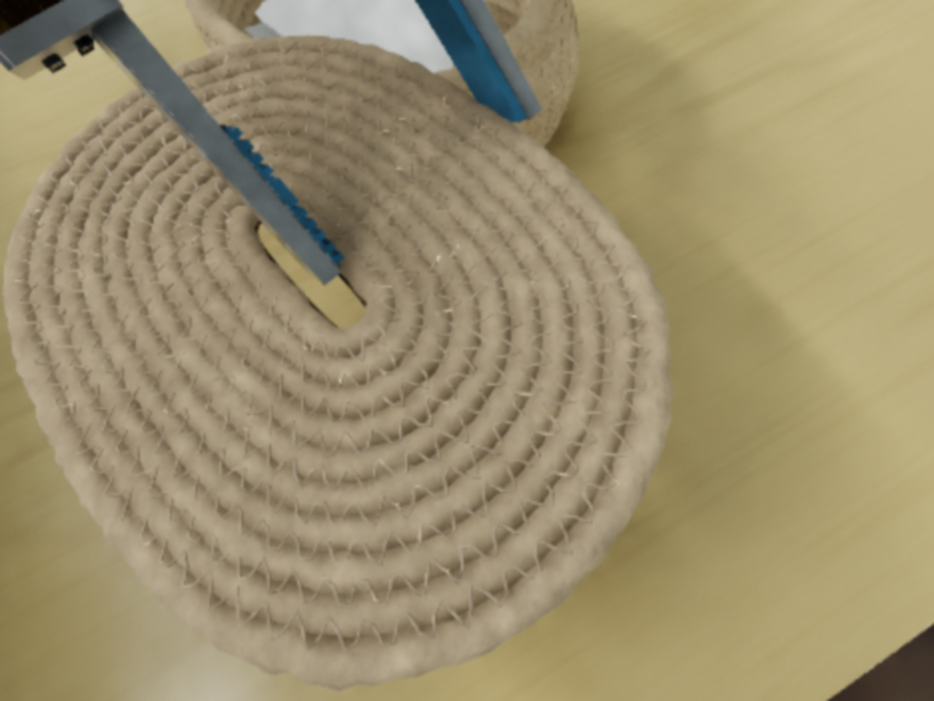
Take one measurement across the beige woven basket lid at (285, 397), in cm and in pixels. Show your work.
Real span ≈ 15.1 cm
Opposite edges: (119, 548), (553, 155)
Span in pixels = √((553 − 119)² + (548 − 155)²) = 585 px
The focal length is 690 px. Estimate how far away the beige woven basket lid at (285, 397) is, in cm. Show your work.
Distance = focal length × real span ÷ span in pixels = 690 × 15.1 ÷ 585 = 17.8 cm
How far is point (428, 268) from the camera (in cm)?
19.5
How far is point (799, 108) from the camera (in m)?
0.360
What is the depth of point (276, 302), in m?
0.194
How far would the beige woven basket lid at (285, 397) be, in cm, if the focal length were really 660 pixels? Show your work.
Distance = focal length × real span ÷ span in pixels = 660 × 15.1 ÷ 585 = 17.0 cm
